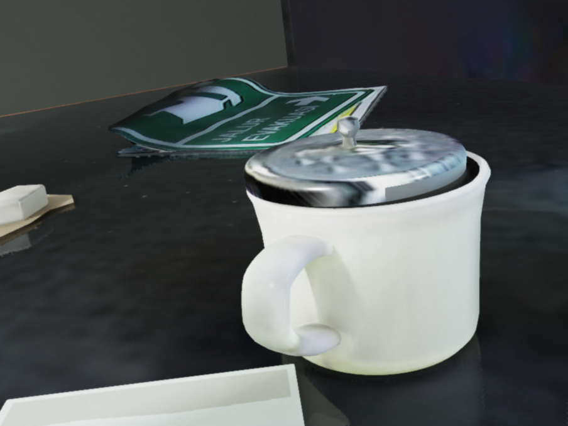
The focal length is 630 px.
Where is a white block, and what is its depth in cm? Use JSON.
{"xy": [0, 204], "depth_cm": 41.9}
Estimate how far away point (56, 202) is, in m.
0.463
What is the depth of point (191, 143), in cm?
59.7
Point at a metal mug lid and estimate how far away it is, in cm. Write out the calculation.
Location: (313, 175)
Opposite edges: (243, 169), (466, 151)
Size in the image = √((466 − 243)² + (169 − 151)²) = 224 px
Physical size ≈ 7.2 cm
Distance = focal length × physical size / size in the image = 630 × 7.2 / 224 = 20.2 cm
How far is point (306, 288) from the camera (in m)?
0.201
